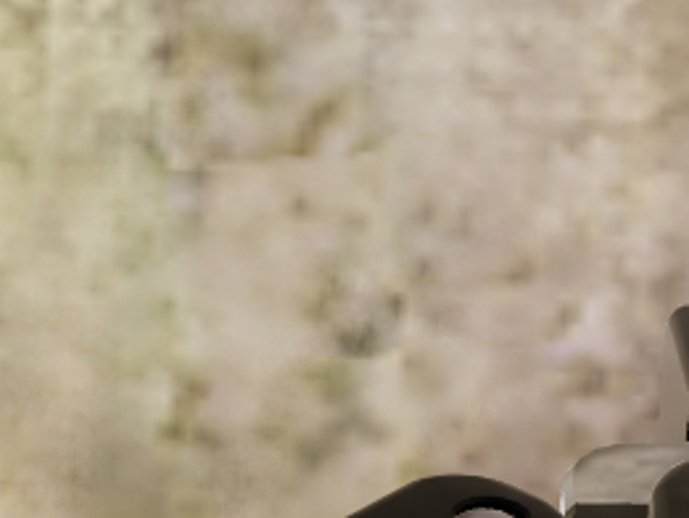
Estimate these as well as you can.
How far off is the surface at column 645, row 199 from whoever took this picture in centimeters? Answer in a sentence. In this image, the depth of the surface at column 645, row 199 is roughly 20.0cm.
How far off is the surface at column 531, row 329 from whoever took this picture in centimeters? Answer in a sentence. In this image, the depth of the surface at column 531, row 329 is roughly 20.2cm.
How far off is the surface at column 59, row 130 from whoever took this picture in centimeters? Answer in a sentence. In this image, the depth of the surface at column 59, row 130 is roughly 21.3cm.
